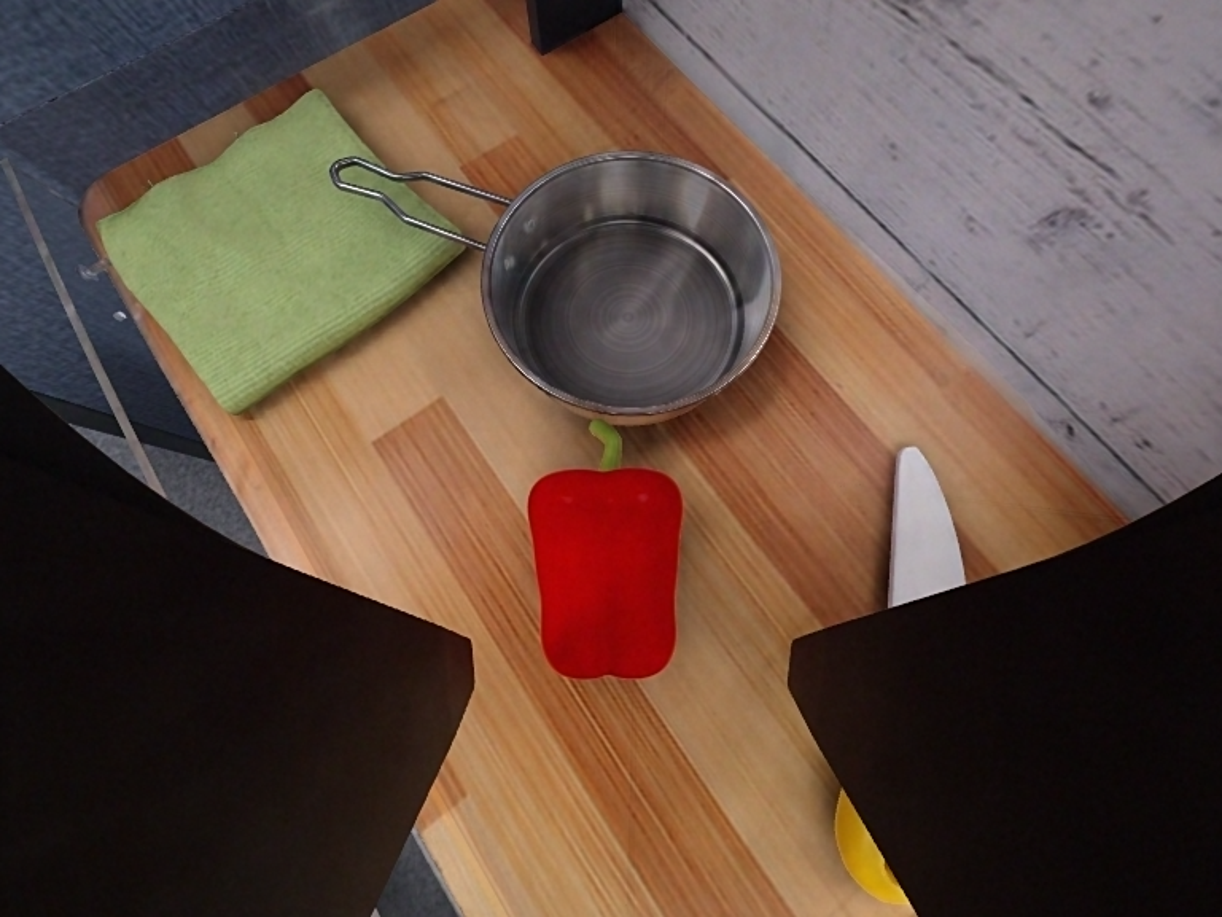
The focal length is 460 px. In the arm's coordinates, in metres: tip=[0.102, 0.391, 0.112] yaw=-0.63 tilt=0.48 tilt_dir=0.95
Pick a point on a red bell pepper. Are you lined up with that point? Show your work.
Red bell pepper: at (632, 628)
Where the gripper would land: (628, 646)
Offset right in the picture ≈ 0.001 m
Offset up in the picture ≈ 0.004 m
Picture right, in the arm's axes = (cos(yaw), sin(yaw)) = (cos(-0.63), sin(-0.63)) = (0.808, -0.589)
Picture up, in the arm's axes = (-sin(yaw), cos(yaw)) = (0.589, 0.808)
Move = offset right × picture right + offset up × picture up = 0.001 × (0.808, -0.589) + 0.004 × (0.589, 0.808) = (0.003, 0.003) m
New position = tip + move = (0.102, 0.391) + (0.003, 0.003) = (0.105, 0.394) m
Length of the move = √(0.003² + 0.003²) = 0.004 m
Lined up (within 0.02 m)? 0.004 < 0.02, so yes
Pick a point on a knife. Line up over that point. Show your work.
Knife: at (922, 559)
Where the gripper would land: (628, 646)
Offset right in the picture ≈ 0.097 m
Offset up in the picture ≈ 0.021 m
Picture right, in the arm's axes = (cos(yaw), sin(yaw)) = (cos(-0.63), sin(-0.63)) = (0.808, -0.589)
Picture up, in the arm's axes = (-sin(yaw), cos(yaw)) = (0.589, 0.808)
Move = offset right × picture right + offset up × picture up = 0.097 × (0.808, -0.589) + 0.021 × (0.589, 0.808) = (0.091, -0.040) m
New position = tip + move = (0.102, 0.391) + (0.091, -0.040) = (0.193, 0.351) m
Length of the move = √(0.091² + (-0.040)²) = 0.099 m
Lined up already (within 0.02 m)? 0.099 ≥ 0.02, so no
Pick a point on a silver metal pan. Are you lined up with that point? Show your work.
Silver metal pan: at (657, 263)
Where the gripper would land: (628, 646)
Offset right in the picture ≈ 0.014 m
Offset up in the picture ≈ 0.137 m
Picture right, in the arm's axes = (cos(yaw), sin(yaw)) = (cos(-0.63), sin(-0.63)) = (0.808, -0.589)
Picture up, in the arm's axes = (-sin(yaw), cos(yaw)) = (0.589, 0.808)
Move = offset right × picture right + offset up × picture up = 0.014 × (0.808, -0.589) + 0.137 × (0.589, 0.808) = (0.092, 0.102) m
New position = tip + move = (0.102, 0.391) + (0.092, 0.102) = (0.194, 0.493) m
Length of the move = √(0.092² + 0.102²) = 0.137 m
Lined up (within 0.02 m)? 0.137 ≥ 0.02, so no
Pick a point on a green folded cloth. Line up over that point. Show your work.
Green folded cloth: at (288, 288)
Where the gripper would land: (628, 646)
Offset right in the picture ≈ -0.124 m
Offset up in the picture ≈ 0.119 m
Picture right, in the arm's axes = (cos(yaw), sin(yaw)) = (cos(-0.63), sin(-0.63)) = (0.808, -0.589)
Picture up, in the arm's axes = (-sin(yaw), cos(yaw)) = (0.589, 0.808)
Move = offset right × picture right + offset up × picture up = -0.124 × (0.808, -0.589) + 0.119 × (0.589, 0.808) = (-0.030, 0.169) m
New position = tip + move = (0.102, 0.391) + (-0.030, 0.169) = (0.072, 0.560) m
Length of the move = √((-0.030)² + 0.169²) = 0.172 m
Lined up already (within 0.02 m)? 0.172 ≥ 0.02, so no
